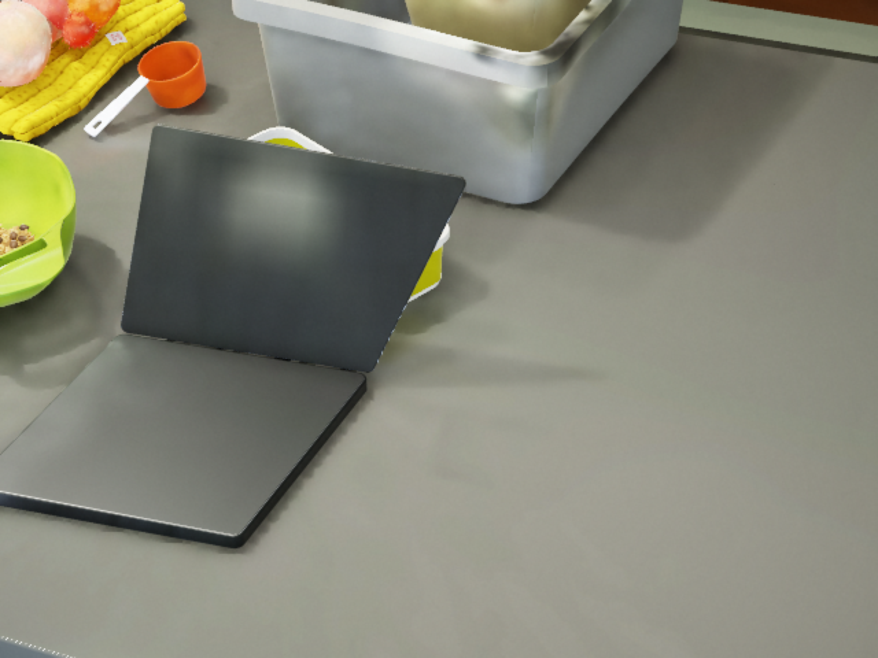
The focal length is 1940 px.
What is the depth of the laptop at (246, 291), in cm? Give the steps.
Real size ≈ 32.7 cm
Opposite edges: (135, 530), (312, 150)
Apparent size = √((312 − 135)² + (530 − 150)²) = 419 px
Distance = focal length × real size ÷ apparent size = 1940 × 32.7 ÷ 419 = 151.4 cm
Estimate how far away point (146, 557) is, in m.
1.40
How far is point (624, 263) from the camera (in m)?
1.67
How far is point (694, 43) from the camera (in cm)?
196.1
